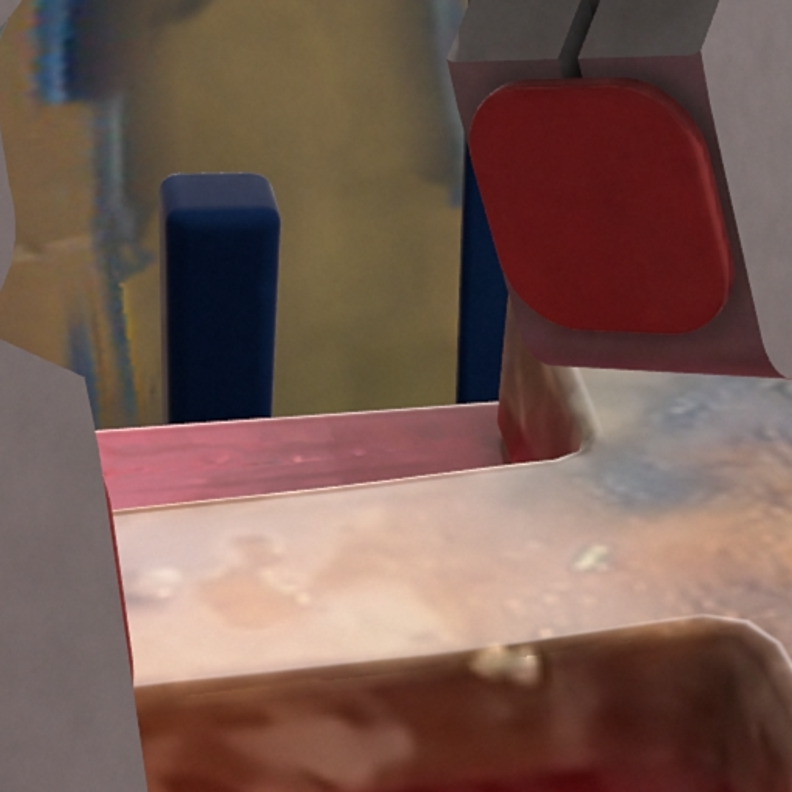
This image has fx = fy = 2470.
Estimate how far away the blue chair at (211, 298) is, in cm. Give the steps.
Physical size ~ 4.7 cm
Edges: (159, 299), (277, 297)
Apparent size = sqrt((277 - 159)**2 + (299 - 297)**2) = 118 px
Distance from the camera = focal length * physical size / apparent size = 2470 * 4.7 / 118 = 98.4 cm
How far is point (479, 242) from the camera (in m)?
1.02
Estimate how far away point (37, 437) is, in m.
0.19
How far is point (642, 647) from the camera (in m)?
0.35
